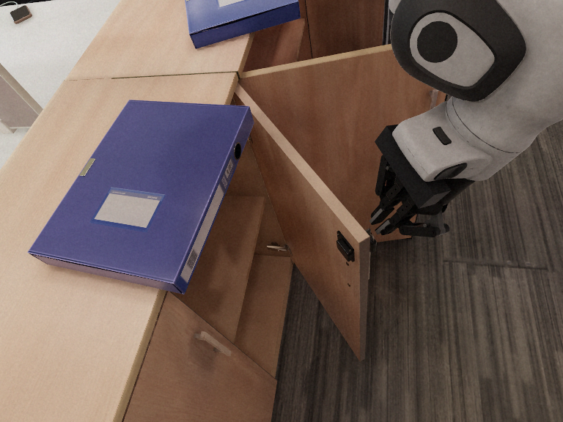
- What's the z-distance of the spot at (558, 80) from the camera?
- Approx. 283 millimeters
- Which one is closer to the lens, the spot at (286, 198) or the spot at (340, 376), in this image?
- The spot at (286, 198)
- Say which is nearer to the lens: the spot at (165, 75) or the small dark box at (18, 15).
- The spot at (165, 75)
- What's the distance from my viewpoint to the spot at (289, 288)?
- Approx. 1398 millimeters
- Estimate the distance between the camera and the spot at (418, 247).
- Approx. 1393 millimeters
